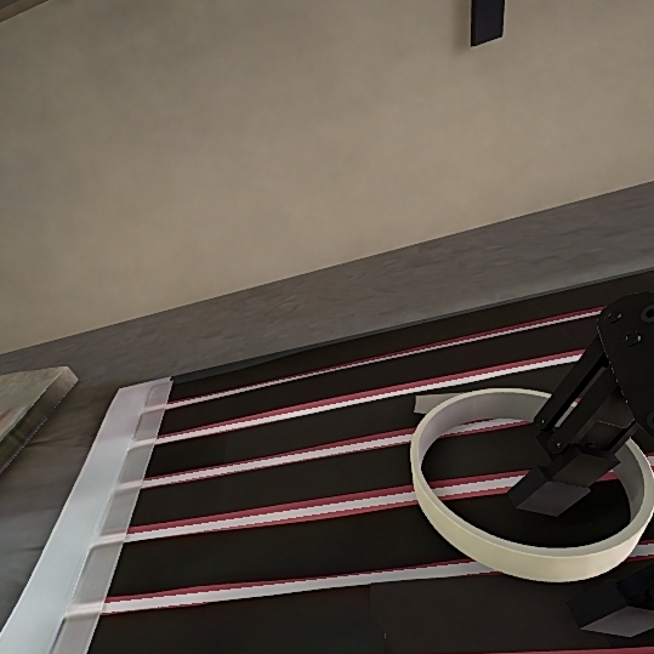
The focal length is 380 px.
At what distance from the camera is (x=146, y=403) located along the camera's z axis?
0.910ft

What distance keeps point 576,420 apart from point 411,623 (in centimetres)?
9.3

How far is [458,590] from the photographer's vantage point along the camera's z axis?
143mm

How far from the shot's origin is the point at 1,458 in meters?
0.25

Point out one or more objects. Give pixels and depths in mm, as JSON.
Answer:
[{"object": "cream masking tape roll", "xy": [493, 398], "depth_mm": 203}, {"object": "white sheet", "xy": [74, 591], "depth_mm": 159}]

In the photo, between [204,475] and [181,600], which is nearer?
[181,600]

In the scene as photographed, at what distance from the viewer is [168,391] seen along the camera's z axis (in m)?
0.29

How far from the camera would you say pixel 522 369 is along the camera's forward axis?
0.795 ft

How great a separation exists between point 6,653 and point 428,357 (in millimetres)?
279

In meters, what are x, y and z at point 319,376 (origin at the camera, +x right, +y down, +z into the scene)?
(-0.010, 0.038, 0.266)

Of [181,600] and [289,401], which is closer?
[181,600]

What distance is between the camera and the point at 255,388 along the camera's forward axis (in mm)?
269

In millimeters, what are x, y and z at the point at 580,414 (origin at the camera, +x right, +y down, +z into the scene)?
(79, 30, 136)

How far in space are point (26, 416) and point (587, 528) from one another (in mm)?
372

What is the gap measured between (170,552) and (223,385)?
128mm

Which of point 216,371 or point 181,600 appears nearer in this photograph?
point 181,600

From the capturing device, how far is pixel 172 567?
16.5cm

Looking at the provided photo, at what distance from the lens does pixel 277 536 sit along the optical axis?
171mm
